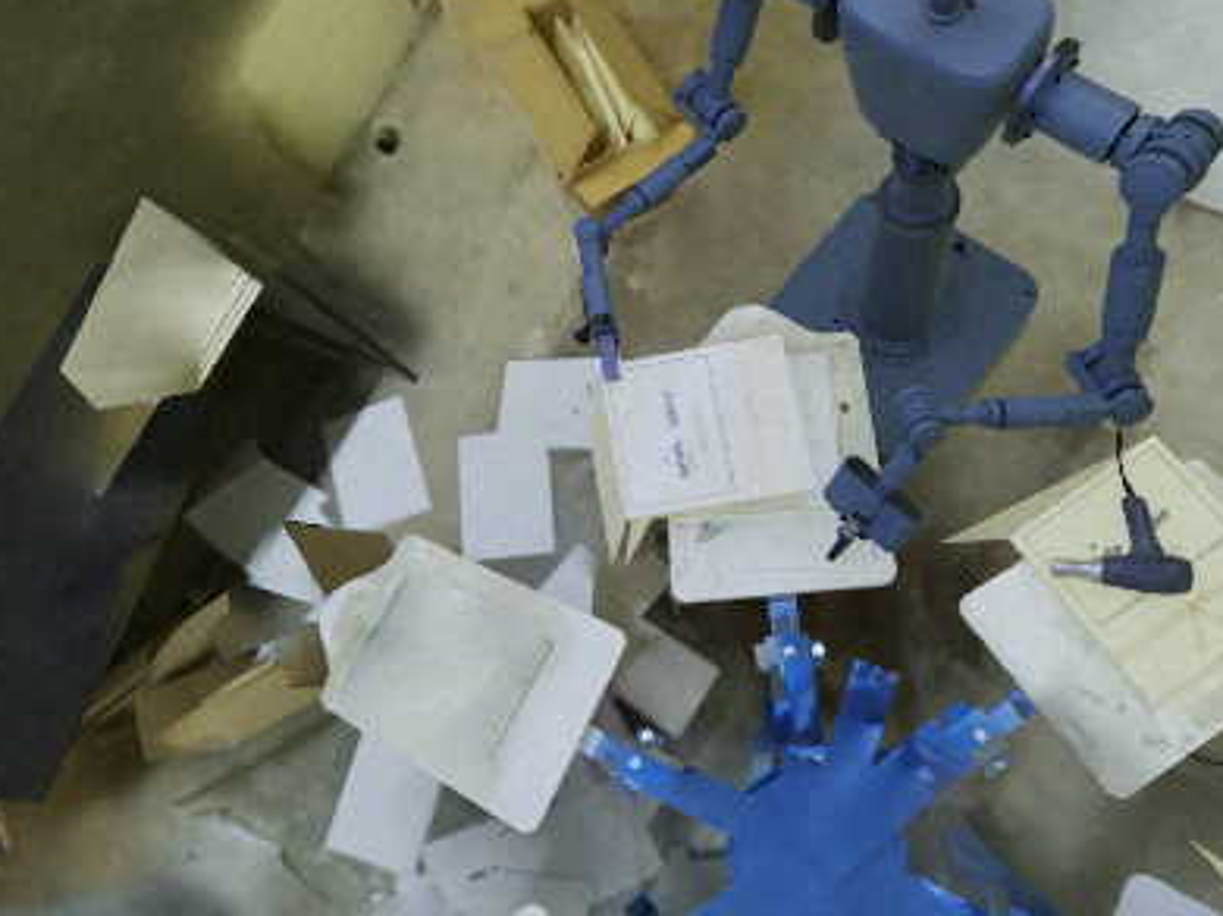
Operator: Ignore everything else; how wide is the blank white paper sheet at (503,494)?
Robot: About 24 centimeters
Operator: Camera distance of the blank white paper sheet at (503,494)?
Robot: About 318 centimeters
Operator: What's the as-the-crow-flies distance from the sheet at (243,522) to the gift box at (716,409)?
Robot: About 174 centimeters
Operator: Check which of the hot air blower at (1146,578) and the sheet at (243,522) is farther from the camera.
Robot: The sheet
